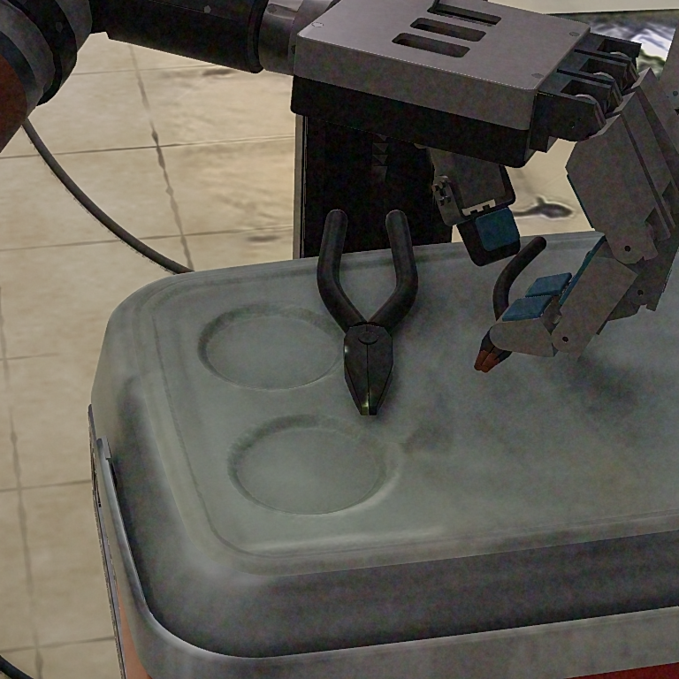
In camera coordinates, the black pliers at (377, 347) have a depth of 91.8 centimetres.
By my estimate, the small pliers at (502, 298) are 92.4 centimetres from the camera.
The distance from the camera to the spot at (369, 152) comes out to 166.4 centimetres.
The spot at (105, 320) is at a depth of 273.2 centimetres.
